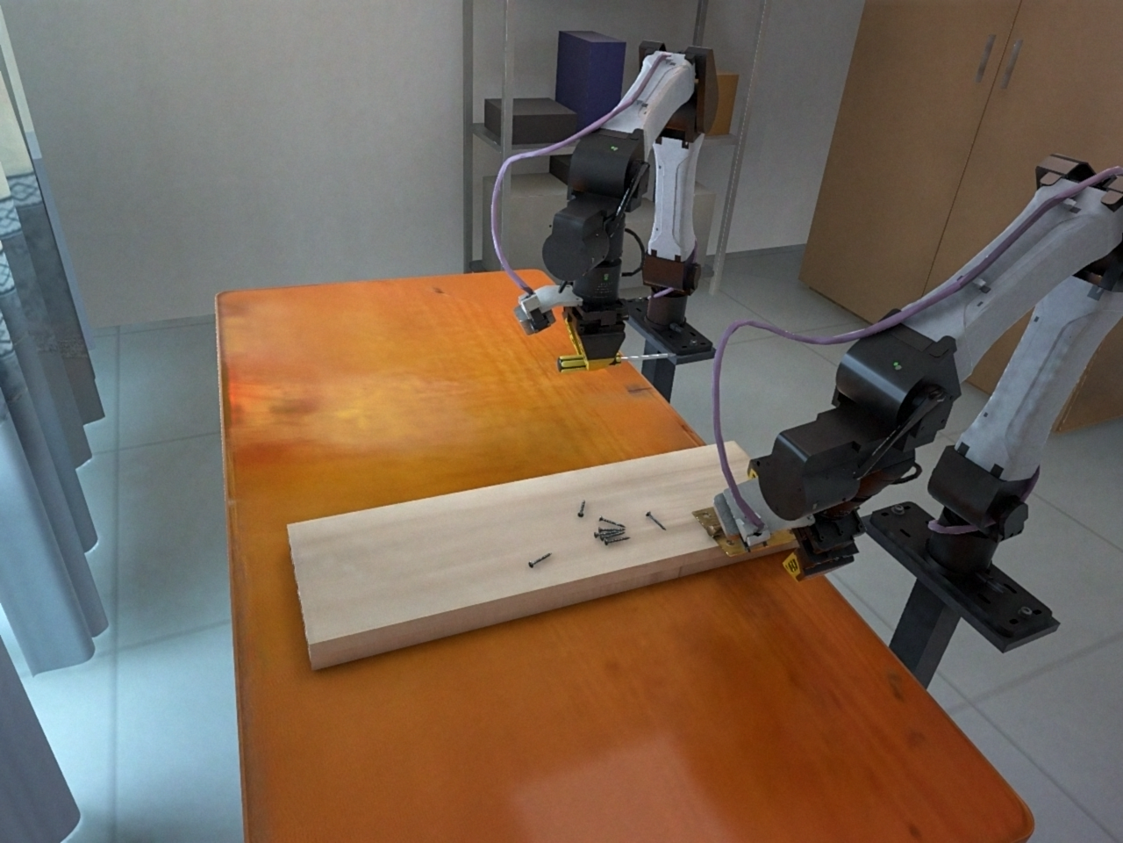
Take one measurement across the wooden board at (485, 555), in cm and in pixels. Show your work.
True span ≈ 42.0 cm
Endpoints: (299, 591), (694, 516)
Apparent span = √((694 - 299)² + (591 - 516)²) = 402 px
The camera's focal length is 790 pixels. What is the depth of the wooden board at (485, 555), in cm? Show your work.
Depth = focal length · true span / apparent span = 790 · 42.0 / 402 = 82.5 cm
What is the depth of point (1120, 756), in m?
1.564
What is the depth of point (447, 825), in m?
0.609
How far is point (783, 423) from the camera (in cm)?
258.3
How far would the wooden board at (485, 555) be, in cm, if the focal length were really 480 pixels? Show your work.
Depth = focal length · true span / apparent span = 480 · 42.0 / 402 = 50.1 cm
